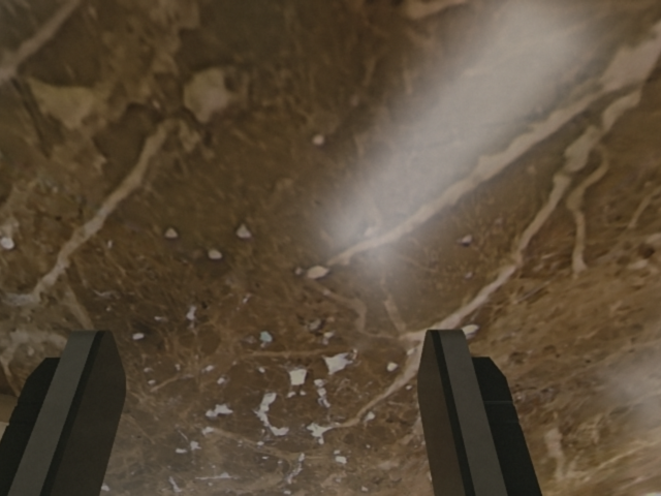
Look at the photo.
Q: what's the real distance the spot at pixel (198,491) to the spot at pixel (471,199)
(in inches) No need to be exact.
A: 7 inches.
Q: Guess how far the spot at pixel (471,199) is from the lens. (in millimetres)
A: 171 millimetres.
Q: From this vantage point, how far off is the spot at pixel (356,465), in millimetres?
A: 262 millimetres.
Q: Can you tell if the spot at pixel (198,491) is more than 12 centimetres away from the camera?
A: Yep.
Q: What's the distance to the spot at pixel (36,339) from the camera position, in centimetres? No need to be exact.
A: 20 centimetres.
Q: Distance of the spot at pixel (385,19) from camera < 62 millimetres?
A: Nope.
